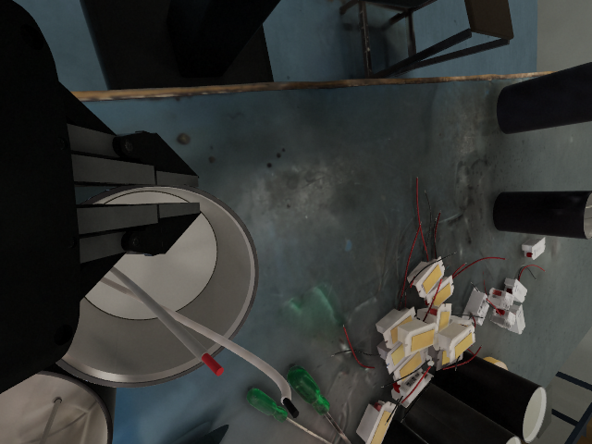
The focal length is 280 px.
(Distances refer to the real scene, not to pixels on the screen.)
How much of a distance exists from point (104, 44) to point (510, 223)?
1215mm

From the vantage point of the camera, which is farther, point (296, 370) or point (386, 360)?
point (386, 360)

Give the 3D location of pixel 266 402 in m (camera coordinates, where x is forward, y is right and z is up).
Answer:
(0.392, -0.041, -0.254)

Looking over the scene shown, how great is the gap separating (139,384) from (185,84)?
1.005 metres

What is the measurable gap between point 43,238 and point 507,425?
737 mm

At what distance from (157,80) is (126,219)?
98.3cm

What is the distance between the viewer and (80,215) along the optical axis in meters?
0.086

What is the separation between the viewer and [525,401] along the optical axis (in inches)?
19.64

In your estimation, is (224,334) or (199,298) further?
(199,298)

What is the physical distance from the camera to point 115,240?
10.5 centimetres

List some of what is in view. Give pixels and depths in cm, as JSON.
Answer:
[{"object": "lamp housing", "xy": [574, 215], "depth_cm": 57.9}, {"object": "metal stool", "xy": [486, 17], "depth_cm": 112.1}, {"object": "taped driver", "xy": [459, 335], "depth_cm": 51.5}]

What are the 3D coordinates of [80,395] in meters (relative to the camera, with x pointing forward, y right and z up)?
(0.225, -0.175, -0.140)

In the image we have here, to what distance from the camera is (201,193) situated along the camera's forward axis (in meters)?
0.147

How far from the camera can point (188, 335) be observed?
9.0 centimetres

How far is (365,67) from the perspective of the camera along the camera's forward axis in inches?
56.24

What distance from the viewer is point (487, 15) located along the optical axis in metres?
1.123

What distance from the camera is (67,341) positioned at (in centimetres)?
6.8
